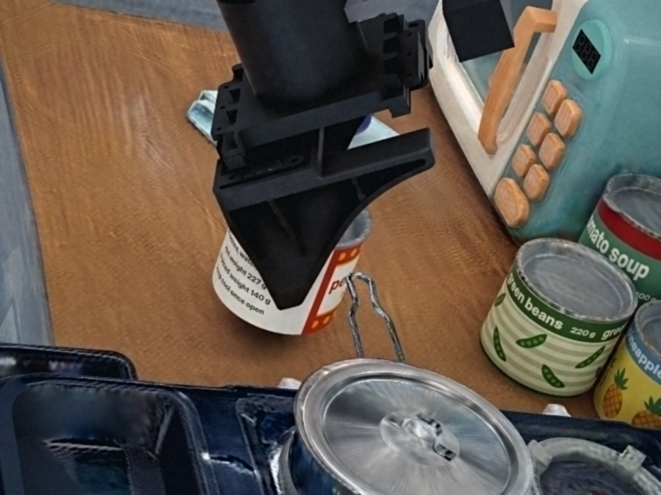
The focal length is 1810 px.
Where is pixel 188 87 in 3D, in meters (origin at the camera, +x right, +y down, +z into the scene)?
(-0.086, -0.097, 1.097)

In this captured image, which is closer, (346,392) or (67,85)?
(346,392)

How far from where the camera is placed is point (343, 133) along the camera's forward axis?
89.9 cm

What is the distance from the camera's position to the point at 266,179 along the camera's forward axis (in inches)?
31.86

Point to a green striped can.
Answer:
(546,366)

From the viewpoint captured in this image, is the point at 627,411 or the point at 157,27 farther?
the point at 157,27

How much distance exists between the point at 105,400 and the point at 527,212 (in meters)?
0.349

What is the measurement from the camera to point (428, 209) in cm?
107.6

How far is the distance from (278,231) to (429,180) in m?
0.274

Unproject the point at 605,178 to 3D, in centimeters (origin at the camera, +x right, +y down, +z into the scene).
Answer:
(15.4, -3.9, 101.7)

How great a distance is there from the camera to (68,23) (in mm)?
1110

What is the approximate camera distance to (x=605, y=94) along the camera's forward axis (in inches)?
38.92

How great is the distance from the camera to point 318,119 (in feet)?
2.672

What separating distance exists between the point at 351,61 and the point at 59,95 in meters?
0.274

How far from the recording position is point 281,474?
2.520ft

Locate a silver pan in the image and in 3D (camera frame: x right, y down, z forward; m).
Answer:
(318, 482), at (-0.005, 0.095, 0.734)

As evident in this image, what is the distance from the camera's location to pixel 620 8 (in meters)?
1.011

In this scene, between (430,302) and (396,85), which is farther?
(430,302)

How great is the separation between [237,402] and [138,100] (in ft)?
1.034
